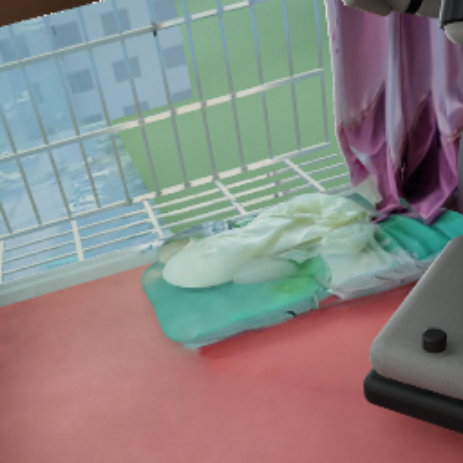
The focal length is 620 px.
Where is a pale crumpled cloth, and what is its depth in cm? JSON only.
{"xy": [359, 248], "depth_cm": 165.7}
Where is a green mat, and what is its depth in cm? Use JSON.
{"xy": [181, 317], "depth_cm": 165.6}
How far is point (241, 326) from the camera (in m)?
1.586
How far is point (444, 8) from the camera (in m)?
0.980
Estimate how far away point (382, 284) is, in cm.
157.0
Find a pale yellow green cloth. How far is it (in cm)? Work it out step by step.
Location: (288, 228)
Endpoints: (165, 280), (350, 200)
Apparent size = √((350 − 165)² + (280 − 200)²) = 202 px
True size ≈ 59.9 cm
Distance = focal length × true size / apparent size = 620 × 59.9 / 202 = 183.9 cm
